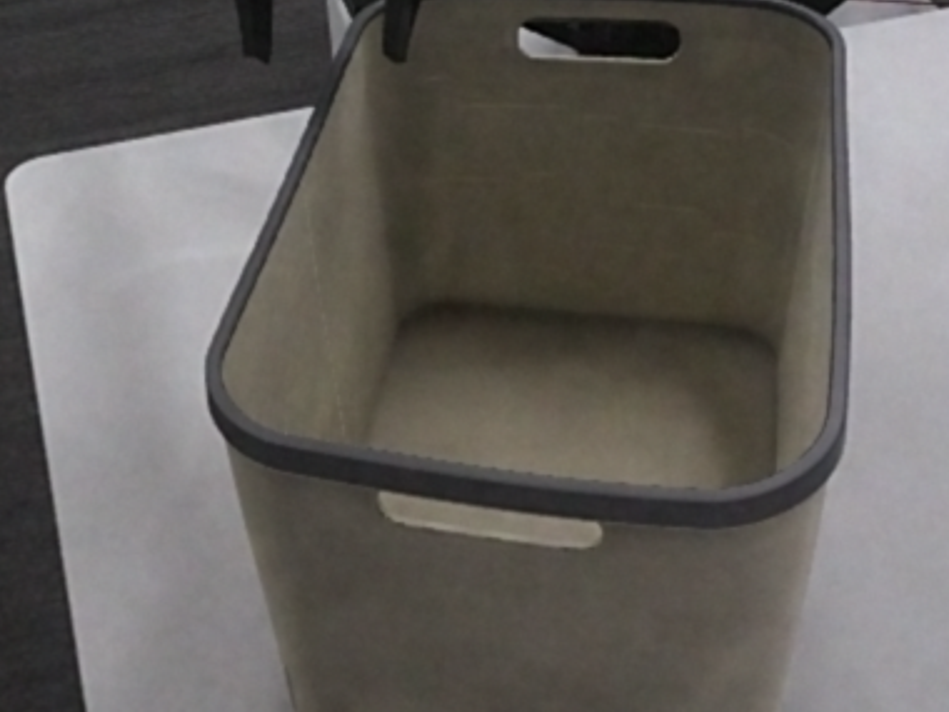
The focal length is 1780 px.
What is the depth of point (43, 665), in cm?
181.6
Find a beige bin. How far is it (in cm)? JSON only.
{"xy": [580, 413], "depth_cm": 98.0}
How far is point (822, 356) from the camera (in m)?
0.762
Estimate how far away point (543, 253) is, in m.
1.031
